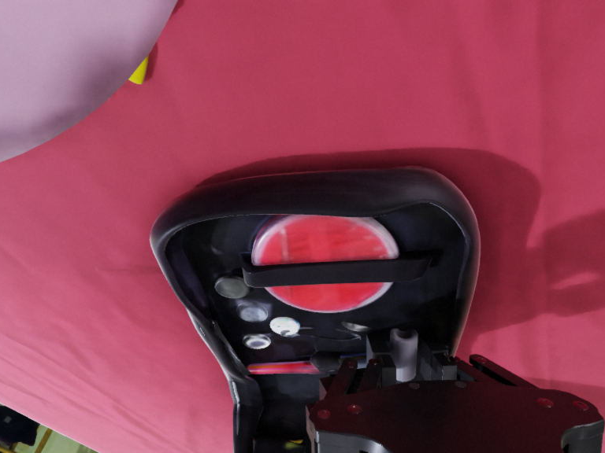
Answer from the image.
point <570, 440> depth value (centimetres)	11.3
the white button at pixel <275, 325> depth value (centimetres)	18.9
point <443, 92> depth value (centimetres)	11.4
point <383, 20> depth value (centimetres)	10.3
